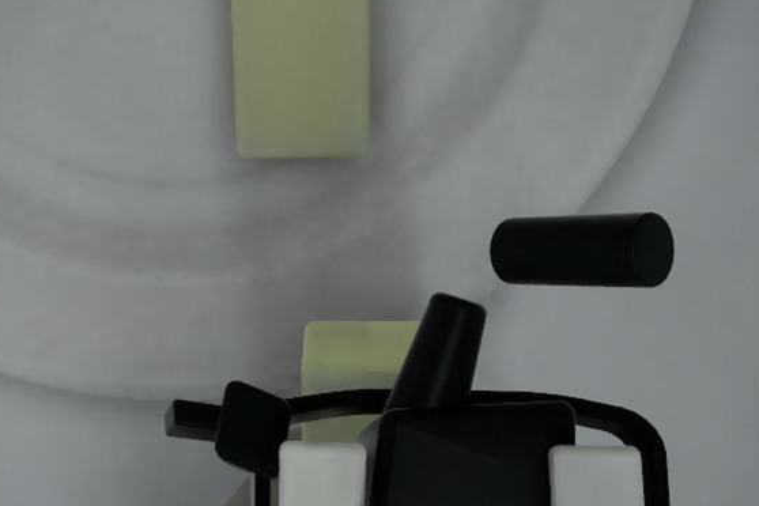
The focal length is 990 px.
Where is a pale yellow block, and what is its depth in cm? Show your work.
Position in the image: (312, 90)
Edges: (232, 50), (369, 50)
Size in the image = 369 − 232 = 137 px
Actual size ≈ 2.0 cm
Distance = focal length × actual size ÷ size in the image = 990 × 2.0 ÷ 137 = 14.5 cm
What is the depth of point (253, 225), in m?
0.174
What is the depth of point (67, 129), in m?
0.169
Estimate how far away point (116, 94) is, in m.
0.167
